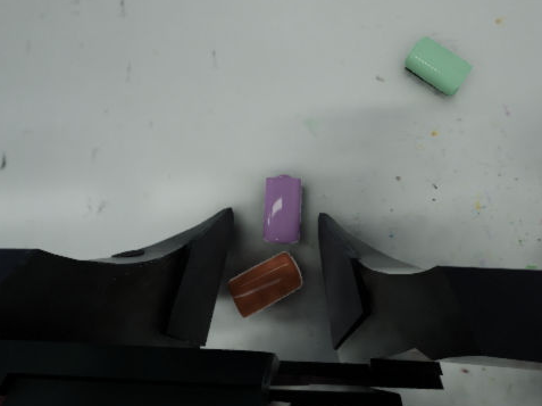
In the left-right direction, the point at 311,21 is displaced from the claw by 2.4 cm to the right.
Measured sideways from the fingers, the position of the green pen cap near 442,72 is 11.1 cm to the right.
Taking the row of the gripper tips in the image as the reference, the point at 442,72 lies above it.
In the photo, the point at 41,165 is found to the left of the gripper.
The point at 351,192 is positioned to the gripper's right.
